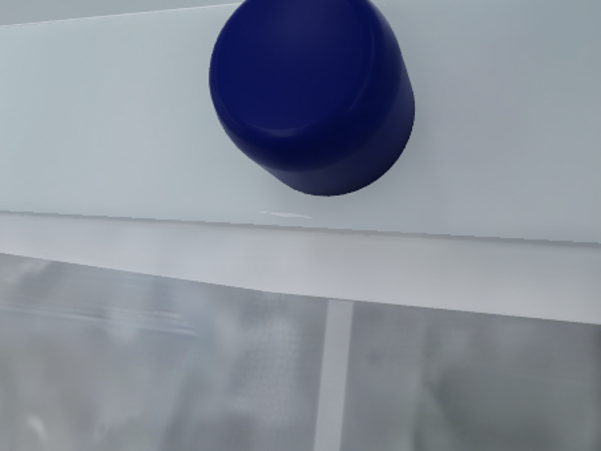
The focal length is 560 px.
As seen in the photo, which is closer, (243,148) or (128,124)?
(243,148)

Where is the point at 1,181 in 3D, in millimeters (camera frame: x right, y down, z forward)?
(-100, -15, 185)

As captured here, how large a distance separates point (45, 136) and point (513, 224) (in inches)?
5.74

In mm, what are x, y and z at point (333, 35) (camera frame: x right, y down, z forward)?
(7, -39, 115)

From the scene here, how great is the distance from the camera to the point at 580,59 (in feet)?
0.44

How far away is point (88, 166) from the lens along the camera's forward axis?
0.574ft

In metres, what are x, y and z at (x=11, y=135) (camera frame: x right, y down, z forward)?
(-0.098, -0.031, 0.188)

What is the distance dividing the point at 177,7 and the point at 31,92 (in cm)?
35.9

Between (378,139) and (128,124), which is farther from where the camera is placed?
(128,124)

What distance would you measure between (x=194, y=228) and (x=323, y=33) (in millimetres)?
76

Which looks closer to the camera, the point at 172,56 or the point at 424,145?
the point at 424,145

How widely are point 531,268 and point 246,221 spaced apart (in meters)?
0.09

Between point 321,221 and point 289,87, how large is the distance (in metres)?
0.04

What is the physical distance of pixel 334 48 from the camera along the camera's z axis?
4.49 inches

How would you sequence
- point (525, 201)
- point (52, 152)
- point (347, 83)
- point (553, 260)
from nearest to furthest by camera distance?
point (347, 83) < point (525, 201) < point (553, 260) < point (52, 152)

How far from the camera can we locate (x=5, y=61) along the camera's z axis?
19.5cm

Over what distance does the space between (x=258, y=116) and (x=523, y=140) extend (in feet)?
0.21

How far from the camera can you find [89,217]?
0.572ft

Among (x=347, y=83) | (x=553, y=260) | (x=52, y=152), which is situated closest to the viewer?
(x=347, y=83)

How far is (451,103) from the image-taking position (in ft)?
0.47

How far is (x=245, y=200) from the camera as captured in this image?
15.6cm

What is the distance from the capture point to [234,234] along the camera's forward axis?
0.573 ft

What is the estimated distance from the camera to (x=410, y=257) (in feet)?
0.61
